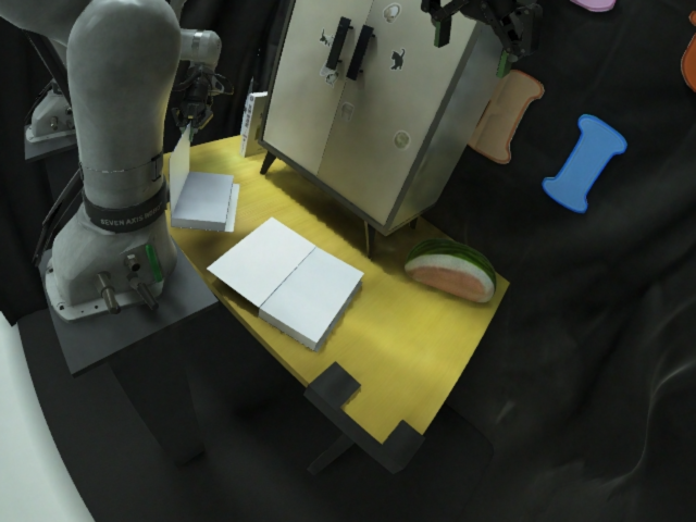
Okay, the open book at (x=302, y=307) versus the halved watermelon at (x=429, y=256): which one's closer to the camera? The open book.
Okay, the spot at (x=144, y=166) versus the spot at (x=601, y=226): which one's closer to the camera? The spot at (x=144, y=166).
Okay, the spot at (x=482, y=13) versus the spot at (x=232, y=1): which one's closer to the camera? The spot at (x=482, y=13).
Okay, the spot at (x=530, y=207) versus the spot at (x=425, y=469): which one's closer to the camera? The spot at (x=530, y=207).
